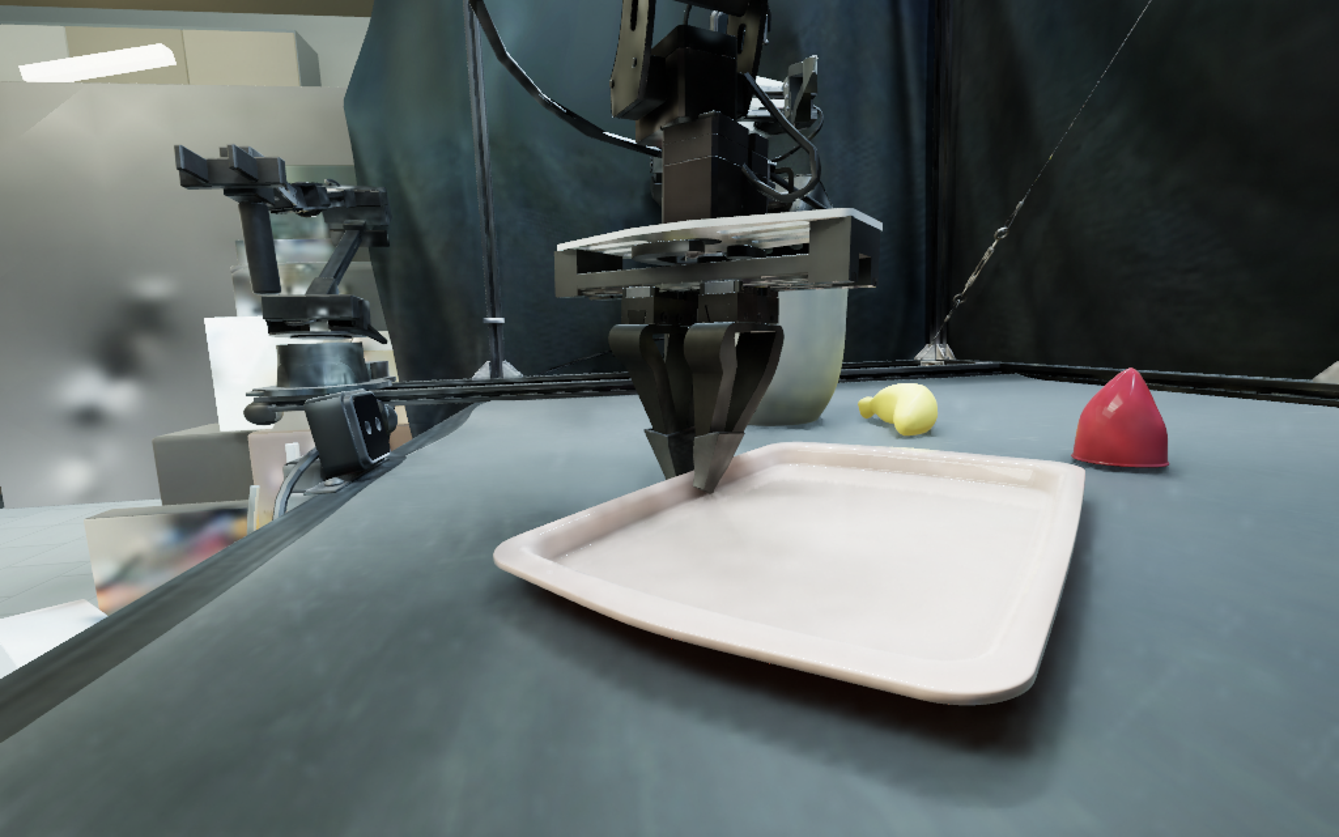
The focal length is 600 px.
Length of the red rounded toy (longest side)?
A. 1.1 cm B. 2.4 cm C. 5.2 cm D. 11.4 cm
C.
What is the distance between the yellow banana near (x=921, y=412) and the pale pink tray near (x=810, y=568), measured point to point?
A. 92.5 cm B. 40.6 cm C. 61.3 cm D. 26.9 cm
D.
